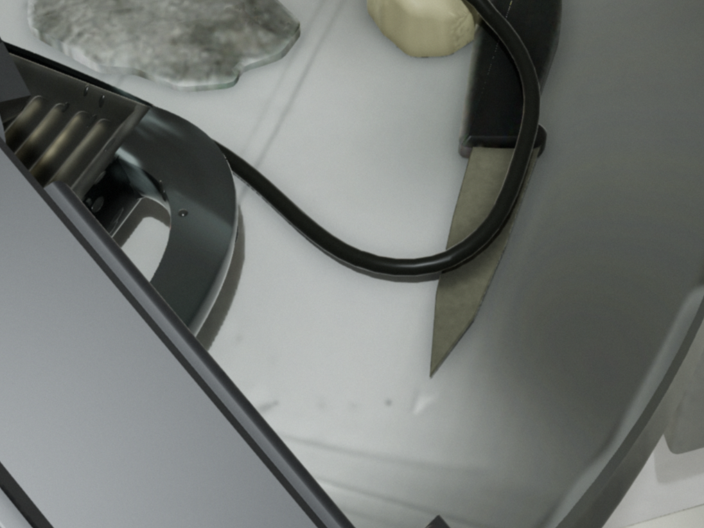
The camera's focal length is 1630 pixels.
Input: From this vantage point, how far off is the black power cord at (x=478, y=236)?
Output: The black power cord at (x=478, y=236) has a depth from the camera of 651 millimeters.
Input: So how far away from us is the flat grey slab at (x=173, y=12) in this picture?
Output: From the viewpoint of this photo, the flat grey slab at (x=173, y=12) is 740 millimeters away.
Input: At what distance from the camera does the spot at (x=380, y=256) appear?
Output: The spot at (x=380, y=256) has a depth from the camera of 652 millimeters.
